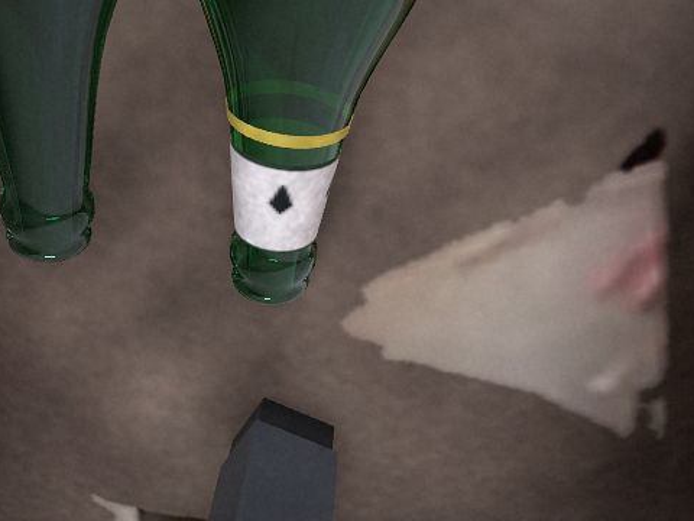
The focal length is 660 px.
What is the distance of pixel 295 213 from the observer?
7.65 inches

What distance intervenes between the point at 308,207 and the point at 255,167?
0.021m

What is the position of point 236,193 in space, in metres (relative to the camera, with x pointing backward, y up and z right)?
(-0.197, 0.020, -0.034)

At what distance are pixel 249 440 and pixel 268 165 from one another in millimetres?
153

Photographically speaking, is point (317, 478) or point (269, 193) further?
point (317, 478)

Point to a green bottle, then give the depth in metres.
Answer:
(294, 91), 0.164 metres

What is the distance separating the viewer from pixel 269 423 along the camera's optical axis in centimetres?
30.0

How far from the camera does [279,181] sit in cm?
18.5

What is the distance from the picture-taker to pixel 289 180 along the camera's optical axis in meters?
0.185

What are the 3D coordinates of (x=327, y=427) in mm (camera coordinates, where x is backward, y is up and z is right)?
(-316, -80, -10)

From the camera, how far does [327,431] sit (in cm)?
31.4

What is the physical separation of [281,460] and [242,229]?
128mm

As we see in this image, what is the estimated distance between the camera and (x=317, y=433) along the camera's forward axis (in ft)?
1.017

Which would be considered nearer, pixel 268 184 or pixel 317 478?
pixel 268 184

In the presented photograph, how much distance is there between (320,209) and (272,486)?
135 mm

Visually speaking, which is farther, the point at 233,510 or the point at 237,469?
the point at 237,469

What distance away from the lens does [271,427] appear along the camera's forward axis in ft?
0.972

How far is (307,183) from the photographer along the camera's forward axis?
0.616ft
